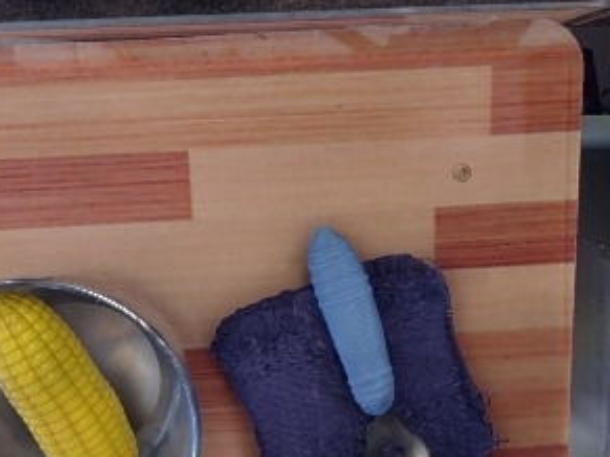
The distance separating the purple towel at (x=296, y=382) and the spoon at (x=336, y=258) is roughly 5.8cm.
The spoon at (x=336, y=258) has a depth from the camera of 21.4cm.
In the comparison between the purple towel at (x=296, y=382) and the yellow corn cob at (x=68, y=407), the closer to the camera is the yellow corn cob.
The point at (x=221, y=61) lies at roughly 20.7cm from the camera.
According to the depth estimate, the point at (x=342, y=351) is 21.6cm from the camera.
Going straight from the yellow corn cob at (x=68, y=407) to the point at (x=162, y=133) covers 11.3cm.
